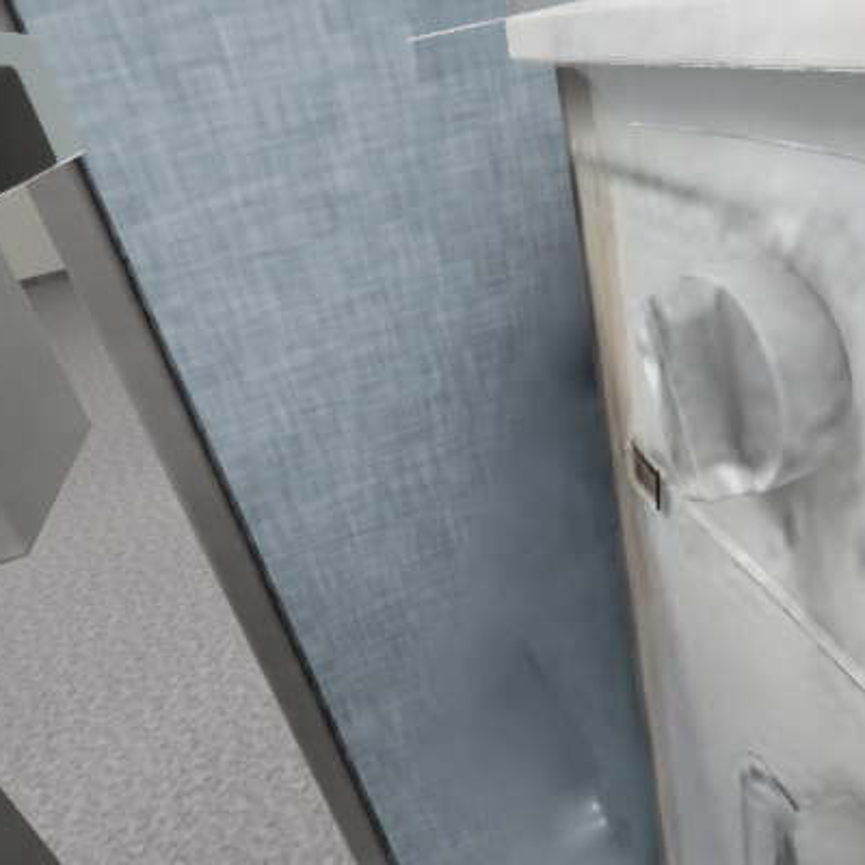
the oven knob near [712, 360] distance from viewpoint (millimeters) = 132
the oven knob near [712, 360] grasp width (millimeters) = 33
